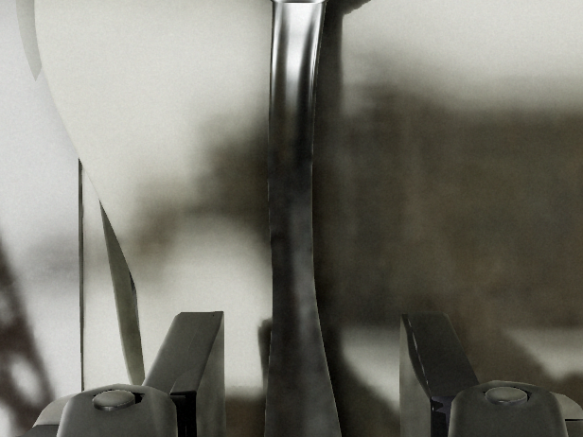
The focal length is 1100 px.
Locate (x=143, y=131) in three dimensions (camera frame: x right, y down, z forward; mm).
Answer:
(-24, -14, 182)

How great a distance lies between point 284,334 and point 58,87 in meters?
0.055

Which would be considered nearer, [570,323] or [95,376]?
[570,323]

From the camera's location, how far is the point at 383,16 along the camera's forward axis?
16.7 centimetres

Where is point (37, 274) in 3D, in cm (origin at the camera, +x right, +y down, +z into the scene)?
(-4.7, 1.0, 20.4)

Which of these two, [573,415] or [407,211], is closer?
[573,415]

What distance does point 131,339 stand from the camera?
0.672ft

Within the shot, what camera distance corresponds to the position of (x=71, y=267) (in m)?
0.202

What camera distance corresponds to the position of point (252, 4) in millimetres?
170

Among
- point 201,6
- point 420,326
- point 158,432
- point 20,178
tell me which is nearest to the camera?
point 158,432

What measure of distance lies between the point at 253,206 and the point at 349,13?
0.120 ft

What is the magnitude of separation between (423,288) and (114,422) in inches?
3.26

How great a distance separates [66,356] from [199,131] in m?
0.057

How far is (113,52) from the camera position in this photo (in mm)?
178

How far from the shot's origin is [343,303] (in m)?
0.188

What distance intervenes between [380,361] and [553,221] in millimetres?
39

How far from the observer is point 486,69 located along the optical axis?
167 millimetres

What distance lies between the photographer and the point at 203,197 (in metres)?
0.185

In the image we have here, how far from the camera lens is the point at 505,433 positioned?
10.7cm

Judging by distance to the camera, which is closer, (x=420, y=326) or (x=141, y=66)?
(x=420, y=326)

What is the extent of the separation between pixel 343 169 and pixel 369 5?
0.089ft

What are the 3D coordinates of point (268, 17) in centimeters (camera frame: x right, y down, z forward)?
(-0.4, -3.1, 17.1)

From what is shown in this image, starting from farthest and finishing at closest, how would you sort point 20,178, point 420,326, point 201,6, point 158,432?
point 20,178 > point 201,6 > point 420,326 > point 158,432
